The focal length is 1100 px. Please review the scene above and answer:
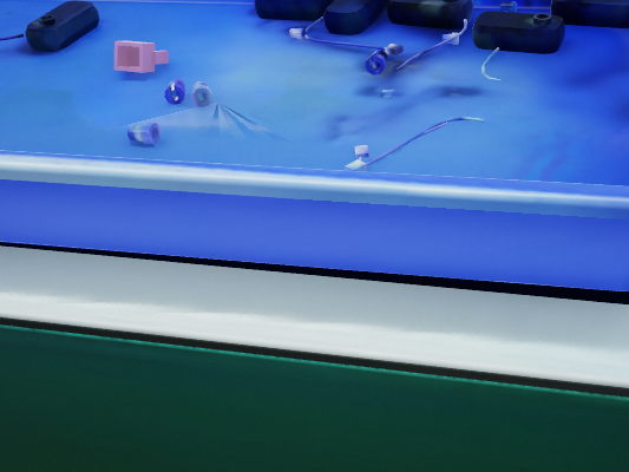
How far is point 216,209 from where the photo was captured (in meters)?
0.392

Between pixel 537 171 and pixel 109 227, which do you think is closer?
pixel 109 227

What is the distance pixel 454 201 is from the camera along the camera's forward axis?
0.350 m

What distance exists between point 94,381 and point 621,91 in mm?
277

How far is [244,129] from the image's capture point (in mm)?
499

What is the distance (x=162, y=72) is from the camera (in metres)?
0.561

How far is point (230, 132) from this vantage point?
19.59 inches

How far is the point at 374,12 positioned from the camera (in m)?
0.586

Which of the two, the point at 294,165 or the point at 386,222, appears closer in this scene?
the point at 386,222

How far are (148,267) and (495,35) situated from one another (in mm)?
229

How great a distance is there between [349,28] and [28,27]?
0.173 meters

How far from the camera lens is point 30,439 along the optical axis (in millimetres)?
345

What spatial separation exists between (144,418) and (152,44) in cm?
26.1

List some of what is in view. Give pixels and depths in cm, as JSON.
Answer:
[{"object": "white rail", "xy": [417, 321], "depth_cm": 37.3}, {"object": "pink connector housing", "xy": [128, 57], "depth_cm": 56.3}, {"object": "small cap", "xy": [133, 132], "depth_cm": 49.2}]

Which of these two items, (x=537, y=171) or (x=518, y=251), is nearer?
(x=518, y=251)

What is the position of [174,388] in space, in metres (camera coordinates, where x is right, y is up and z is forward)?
(-0.046, -0.050, 0.360)

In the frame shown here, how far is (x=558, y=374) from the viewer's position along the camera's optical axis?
34.5 cm

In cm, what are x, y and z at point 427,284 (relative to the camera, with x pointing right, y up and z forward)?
(4.1, -1.8, 39.6)
